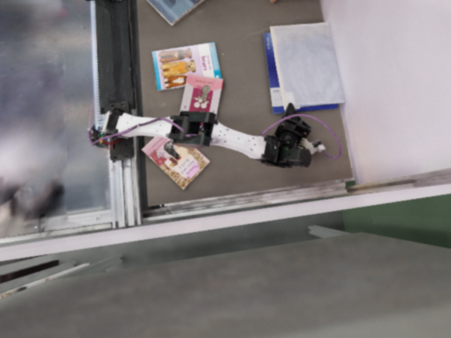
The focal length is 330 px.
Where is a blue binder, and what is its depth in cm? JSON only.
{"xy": [272, 66], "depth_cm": 121.4}
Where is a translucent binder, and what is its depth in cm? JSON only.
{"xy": [308, 70], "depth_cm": 122.3}
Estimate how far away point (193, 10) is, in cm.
126.0
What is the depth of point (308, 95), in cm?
120.0
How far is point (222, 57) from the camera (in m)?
1.226
